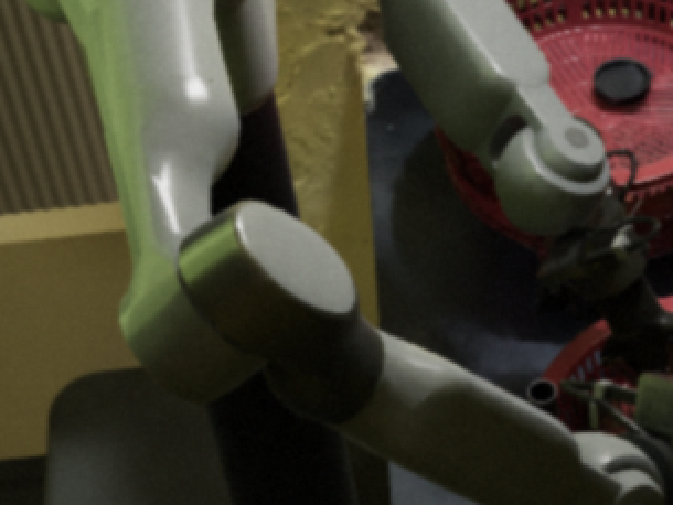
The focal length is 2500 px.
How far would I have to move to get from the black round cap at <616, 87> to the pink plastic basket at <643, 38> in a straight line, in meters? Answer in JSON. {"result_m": 0.08}
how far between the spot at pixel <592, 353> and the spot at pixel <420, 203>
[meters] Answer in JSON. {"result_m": 0.31}
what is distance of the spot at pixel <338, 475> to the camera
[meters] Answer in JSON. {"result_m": 2.53}
